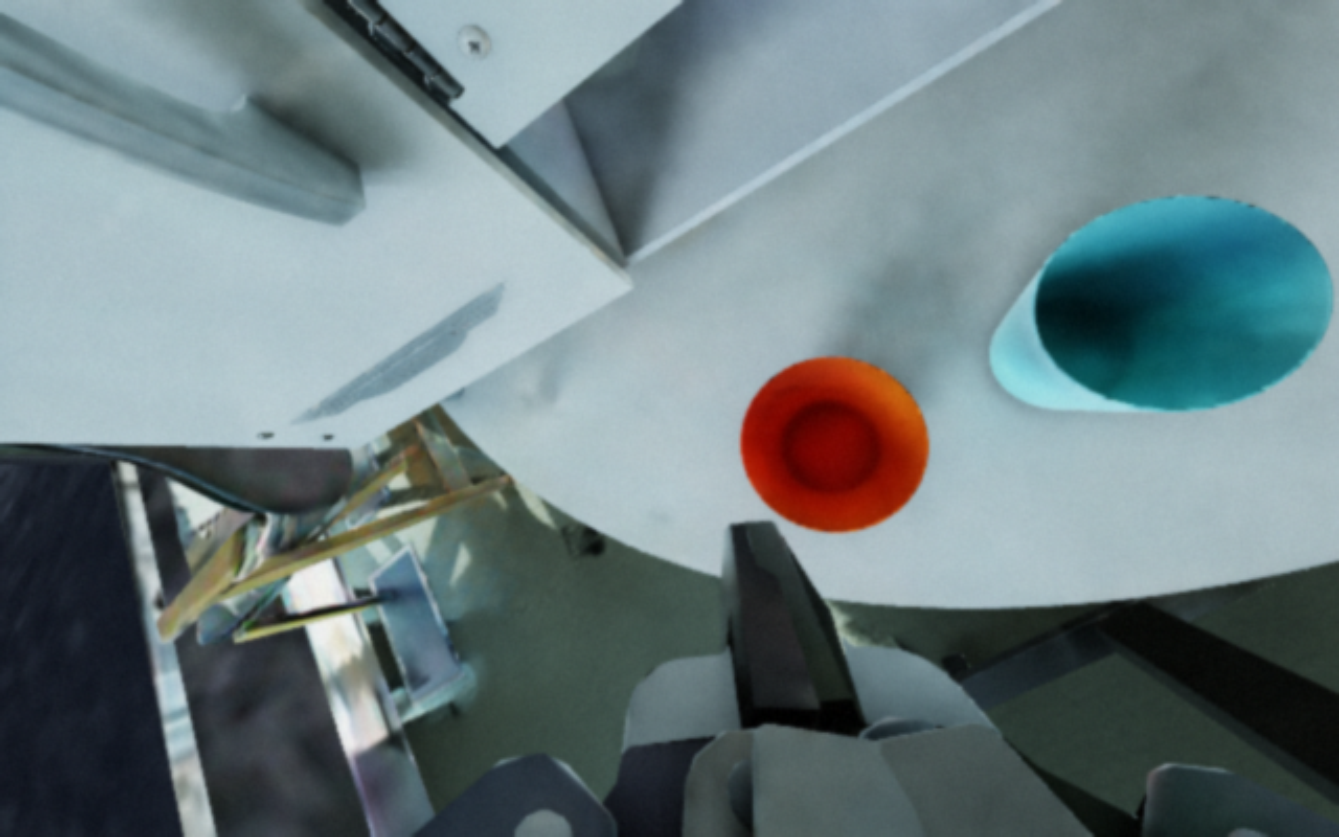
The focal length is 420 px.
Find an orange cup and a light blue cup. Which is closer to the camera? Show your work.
Orange cup: at (808, 438), depth ~ 26.3 cm
Light blue cup: at (1218, 329), depth ~ 16.5 cm
Depths: 16.5 < 26.3
Answer: light blue cup
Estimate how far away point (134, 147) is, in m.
0.08
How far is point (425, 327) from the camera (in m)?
0.21
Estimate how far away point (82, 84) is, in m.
0.07
